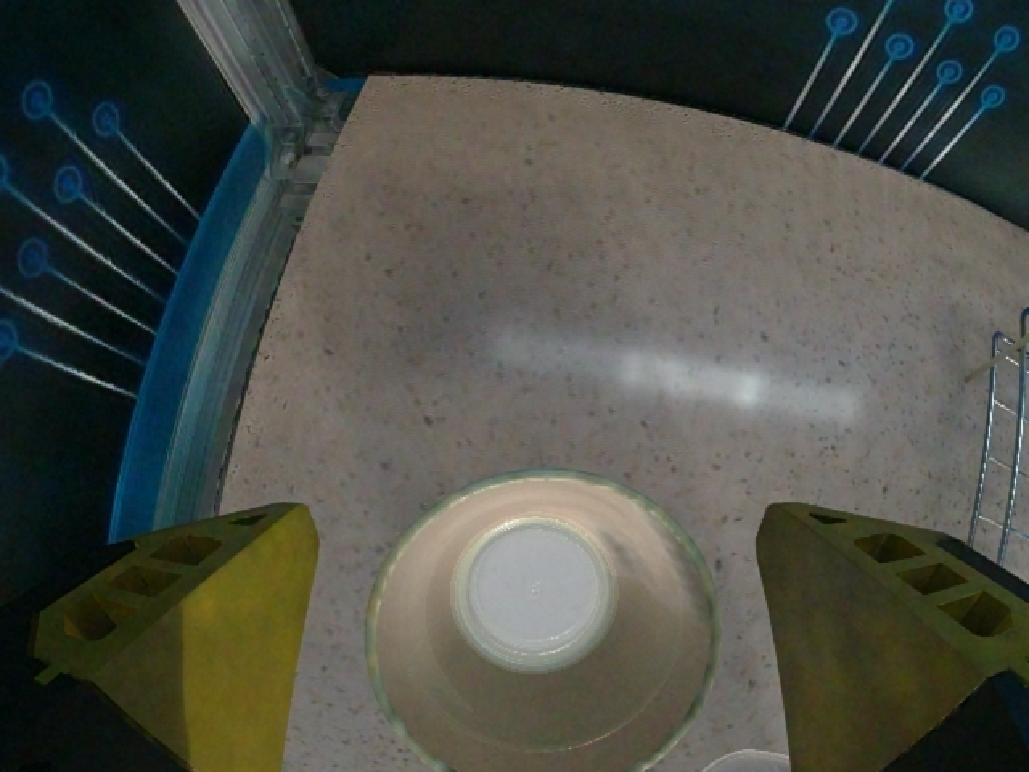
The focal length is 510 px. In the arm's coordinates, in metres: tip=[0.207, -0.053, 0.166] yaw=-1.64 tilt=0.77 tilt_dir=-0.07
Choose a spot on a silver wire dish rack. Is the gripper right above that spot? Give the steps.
Silver wire dish rack: at (1021, 348)
Going straight down, the gripper lands at: (532, 529)
Gap right in the image ≈ 0.237 m
Gap up in the image ≈ 0.064 m
Image right, in the arm's axes = (cos(yaw), sin(yaw)) = (cos(-1.64), sin(-1.64)) = (-0.069, -0.998)
Image up, in the arm's axes = (-sin(yaw), cos(yaw)) = (0.998, -0.069)
Move = gap right · image right + gap up · image up = 0.237 · (-0.069, -0.998) + 0.064 · (0.998, -0.069) = (0.048, -0.241) m
Target = tip + move = (0.207, -0.053) + (0.048, -0.241) = (0.255, -0.294) m
Distance to move = √(0.048² + (-0.241)²) = 0.246 m
Lined up (within 0.02 m)? 0.246 ≥ 0.02, so no
